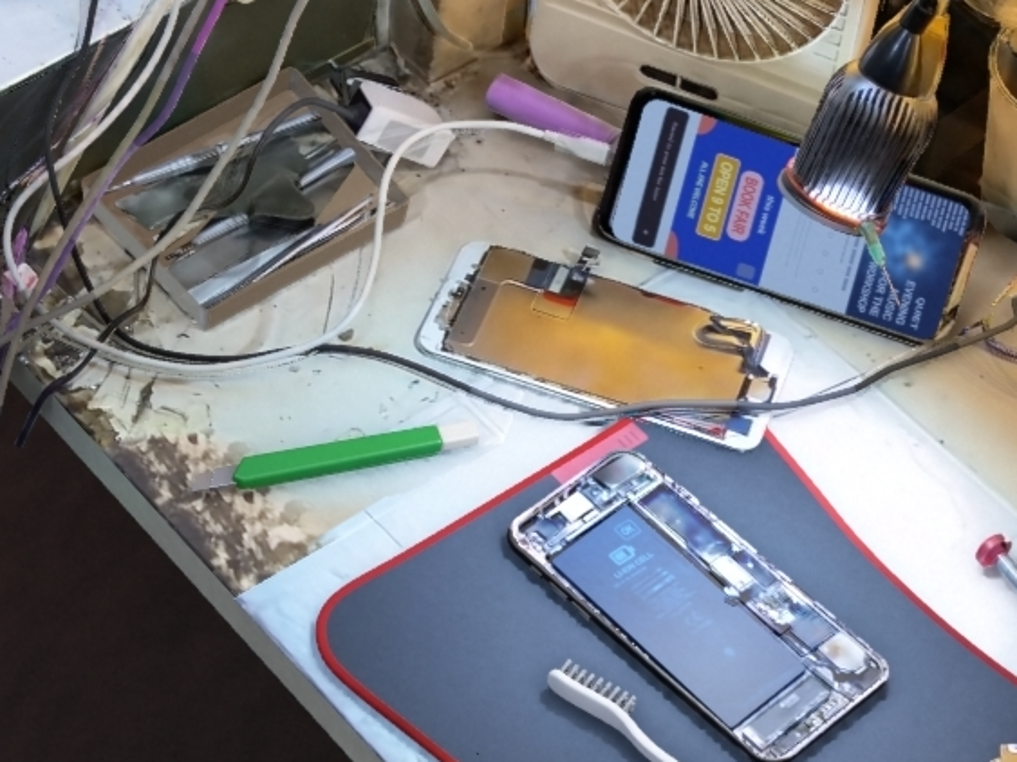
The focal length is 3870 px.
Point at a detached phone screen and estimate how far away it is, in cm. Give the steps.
Location: (488, 302)
Opposite edges: (446, 279), (781, 386)
Span in pixels = sqrt((781 - 446)**2 + (386 - 279)**2) = 352 px
True span ~ 15.6 cm
Depth = focal length * true span / span in pixels = 3870 * 15.6 / 352 = 171.5 cm
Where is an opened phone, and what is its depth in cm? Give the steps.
Location: (745, 632)
Opposite edges: (560, 487), (835, 725)
Span in pixels = sqrt((835 - 560)**2 + (725 - 487)**2) = 364 px
True span ~ 15.6 cm
Depth = focal length * true span / span in pixels = 3870 * 15.6 / 364 = 165.9 cm
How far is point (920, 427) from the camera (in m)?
1.696
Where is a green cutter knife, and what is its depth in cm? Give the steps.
Location: (333, 461)
Opposite edges: (193, 482), (480, 433)
Span in pixels = sqrt((480 - 193)**2 + (482 - 433)**2) = 291 px
True span ~ 12.7 cm
Depth = focal length * true span / span in pixels = 3870 * 12.7 / 291 = 168.9 cm
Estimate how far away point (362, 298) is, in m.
1.697
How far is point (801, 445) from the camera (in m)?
1.686
